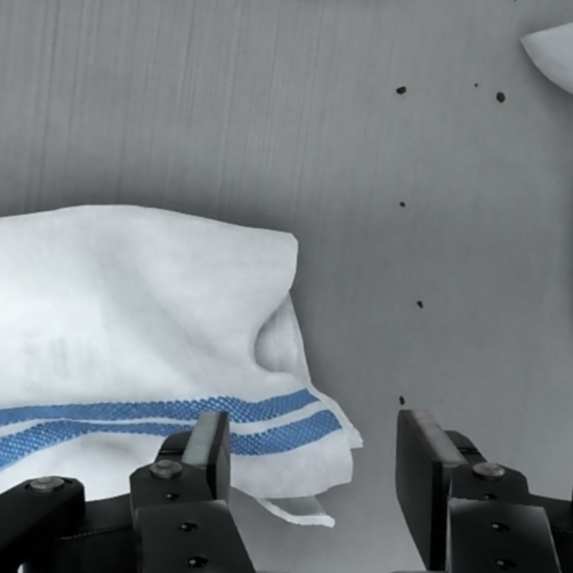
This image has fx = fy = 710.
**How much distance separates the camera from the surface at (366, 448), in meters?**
About 0.390 meters.

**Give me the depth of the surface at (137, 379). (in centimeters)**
About 24.3 centimeters.

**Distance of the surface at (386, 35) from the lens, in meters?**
About 0.365 meters.

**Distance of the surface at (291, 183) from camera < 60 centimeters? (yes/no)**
Yes.

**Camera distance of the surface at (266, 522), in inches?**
About 14.1 inches.

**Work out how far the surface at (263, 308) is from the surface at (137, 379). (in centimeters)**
About 7.5 centimeters.

